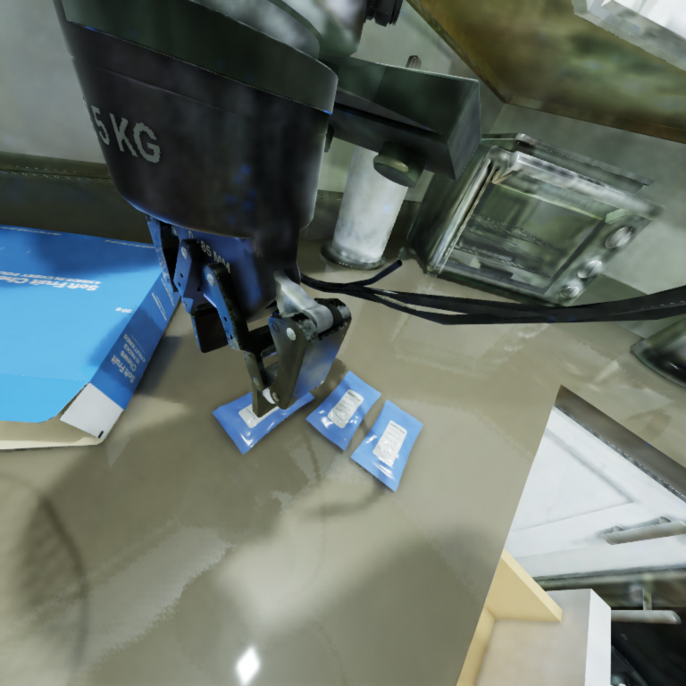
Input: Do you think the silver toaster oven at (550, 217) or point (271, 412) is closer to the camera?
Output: Point (271, 412).
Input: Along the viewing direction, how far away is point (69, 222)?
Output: 33.3 cm.
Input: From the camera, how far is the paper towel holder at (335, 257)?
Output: 54.9 cm.
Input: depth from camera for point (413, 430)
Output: 27.1 cm.
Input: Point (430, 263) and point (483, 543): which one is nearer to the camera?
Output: Point (483, 543).
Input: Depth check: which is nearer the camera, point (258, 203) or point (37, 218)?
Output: Point (258, 203).
